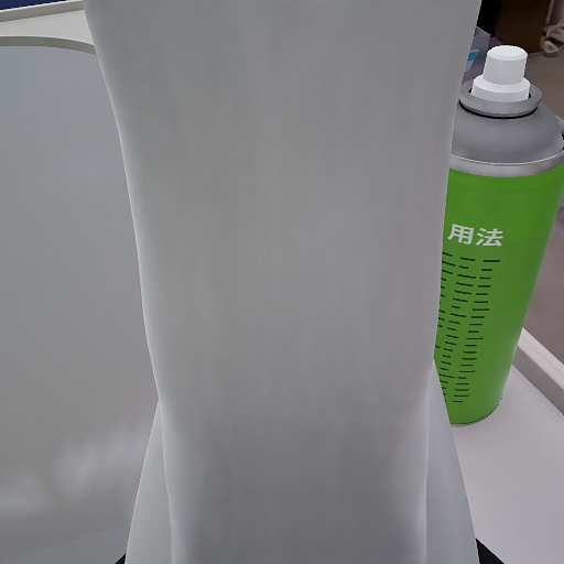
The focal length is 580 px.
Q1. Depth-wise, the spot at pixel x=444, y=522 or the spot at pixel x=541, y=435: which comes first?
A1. Looks like the spot at pixel x=444, y=522.

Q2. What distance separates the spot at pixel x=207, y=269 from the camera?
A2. Roughly 3.7 cm from the viewpoint.

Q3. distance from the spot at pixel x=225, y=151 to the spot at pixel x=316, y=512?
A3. Around 2.7 cm, point to point.

